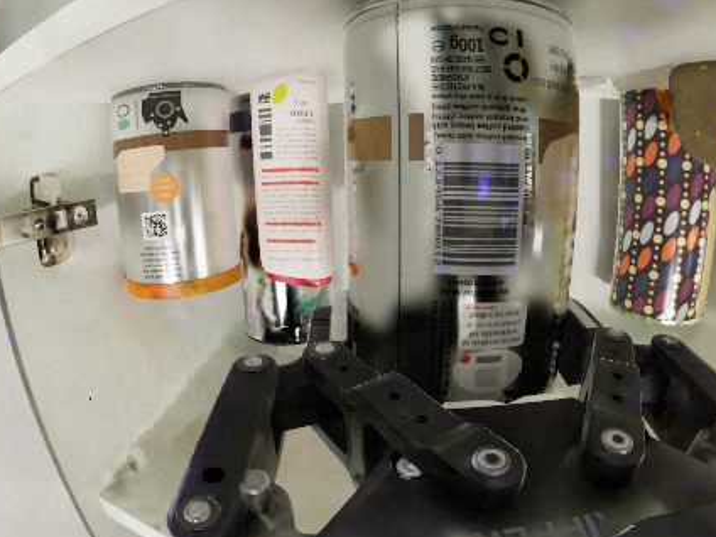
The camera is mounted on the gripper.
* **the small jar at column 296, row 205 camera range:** 22.9 cm
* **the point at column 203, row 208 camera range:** 22.1 cm
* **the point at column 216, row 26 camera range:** 12.1 cm
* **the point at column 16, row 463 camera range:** 17.1 cm
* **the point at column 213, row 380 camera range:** 34.4 cm
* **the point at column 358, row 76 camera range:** 10.6 cm
